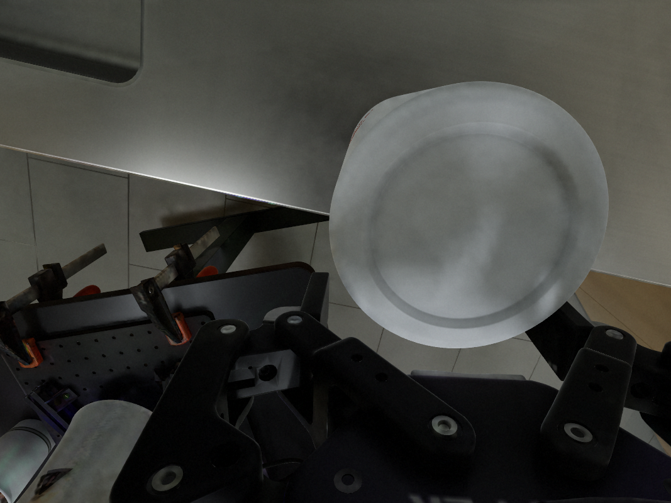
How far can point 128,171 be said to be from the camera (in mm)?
357

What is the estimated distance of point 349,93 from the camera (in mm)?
319

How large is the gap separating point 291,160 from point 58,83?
7.89 inches

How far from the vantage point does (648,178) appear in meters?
0.33

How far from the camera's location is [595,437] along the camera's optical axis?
70 millimetres

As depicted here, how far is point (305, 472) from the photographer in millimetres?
71

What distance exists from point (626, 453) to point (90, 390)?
67.5cm

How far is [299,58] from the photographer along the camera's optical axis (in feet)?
1.03

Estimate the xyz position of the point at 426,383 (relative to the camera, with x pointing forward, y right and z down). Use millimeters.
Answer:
(93, 23, 33)

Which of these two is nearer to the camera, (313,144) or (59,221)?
(313,144)

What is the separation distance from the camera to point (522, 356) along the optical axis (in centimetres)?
139.6

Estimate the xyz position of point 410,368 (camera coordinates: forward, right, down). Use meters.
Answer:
(1.447, 0.291, 0.448)

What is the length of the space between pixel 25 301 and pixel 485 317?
0.65 m

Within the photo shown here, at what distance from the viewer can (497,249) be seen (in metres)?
0.12

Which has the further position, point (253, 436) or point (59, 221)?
point (59, 221)

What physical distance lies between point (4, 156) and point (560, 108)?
5.252ft

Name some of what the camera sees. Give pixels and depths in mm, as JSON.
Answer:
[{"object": "white bottle", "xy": [492, 221], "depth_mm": 118}]

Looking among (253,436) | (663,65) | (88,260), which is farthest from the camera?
(88,260)
